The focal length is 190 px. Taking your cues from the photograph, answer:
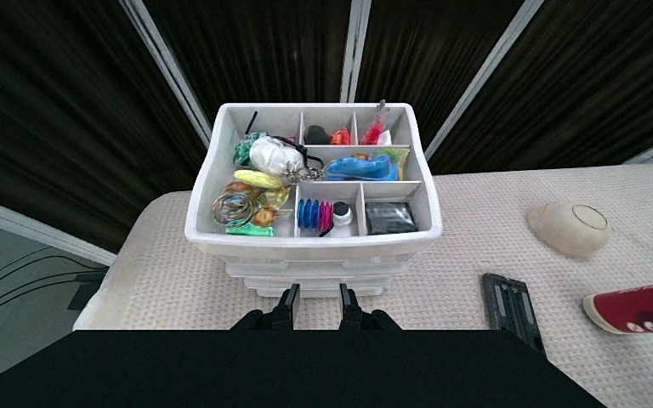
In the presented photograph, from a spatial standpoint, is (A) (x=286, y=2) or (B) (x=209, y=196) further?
(A) (x=286, y=2)

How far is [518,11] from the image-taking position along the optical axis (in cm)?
55.4

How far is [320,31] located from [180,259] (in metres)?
0.62

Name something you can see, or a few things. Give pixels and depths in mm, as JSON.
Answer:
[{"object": "black hair tie", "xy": [303, 150], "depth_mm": 190}, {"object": "red packet", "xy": [367, 137], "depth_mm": 205}, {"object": "red bottle", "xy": [638, 300], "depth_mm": 259}]

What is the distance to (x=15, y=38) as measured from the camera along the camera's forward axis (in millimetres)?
310

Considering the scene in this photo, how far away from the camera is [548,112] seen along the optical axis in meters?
0.65

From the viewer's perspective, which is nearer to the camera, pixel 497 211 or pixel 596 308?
pixel 596 308

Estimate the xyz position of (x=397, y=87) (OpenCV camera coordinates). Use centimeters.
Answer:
(25.4, -41.8, 69.5)

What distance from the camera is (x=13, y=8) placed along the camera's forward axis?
0.972 ft

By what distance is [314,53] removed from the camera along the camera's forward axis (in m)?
0.54

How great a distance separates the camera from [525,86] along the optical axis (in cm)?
65.7

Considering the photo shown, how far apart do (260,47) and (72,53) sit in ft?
1.15

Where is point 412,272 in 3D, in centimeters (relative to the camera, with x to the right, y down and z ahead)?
(15.5, 12.3, 35.0)

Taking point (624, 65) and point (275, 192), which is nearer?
point (275, 192)

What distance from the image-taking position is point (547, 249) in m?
0.38

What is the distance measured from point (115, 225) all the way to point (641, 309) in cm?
106.9

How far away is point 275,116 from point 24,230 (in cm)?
64.7

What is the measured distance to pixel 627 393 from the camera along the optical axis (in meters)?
0.26
